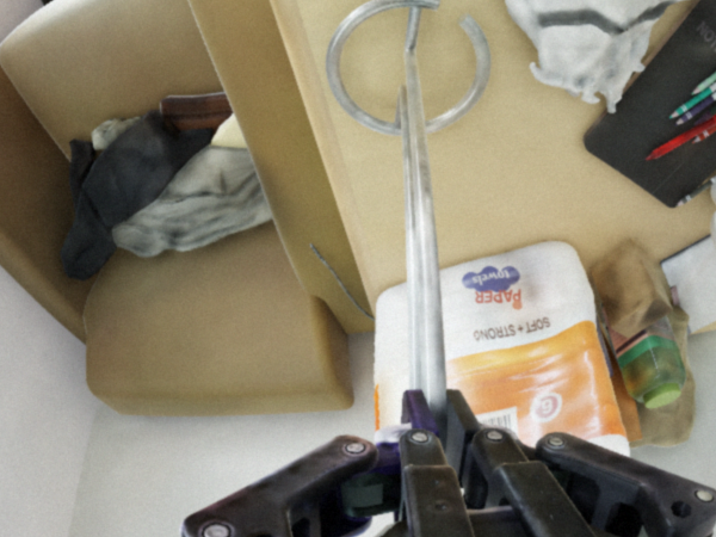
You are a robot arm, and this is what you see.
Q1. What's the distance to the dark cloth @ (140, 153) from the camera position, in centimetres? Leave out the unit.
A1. 71.1

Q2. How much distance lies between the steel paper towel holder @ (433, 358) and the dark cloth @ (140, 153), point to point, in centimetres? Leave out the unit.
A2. 72.9

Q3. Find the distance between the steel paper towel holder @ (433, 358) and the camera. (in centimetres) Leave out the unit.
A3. 16.3

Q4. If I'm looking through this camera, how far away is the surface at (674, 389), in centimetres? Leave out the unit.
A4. 49.6

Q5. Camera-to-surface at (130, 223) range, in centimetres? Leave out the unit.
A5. 82.3

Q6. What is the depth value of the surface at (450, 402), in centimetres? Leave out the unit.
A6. 14.7

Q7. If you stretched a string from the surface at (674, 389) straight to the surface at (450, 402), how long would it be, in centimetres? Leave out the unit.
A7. 55.3

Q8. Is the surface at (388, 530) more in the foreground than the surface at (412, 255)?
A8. Yes.

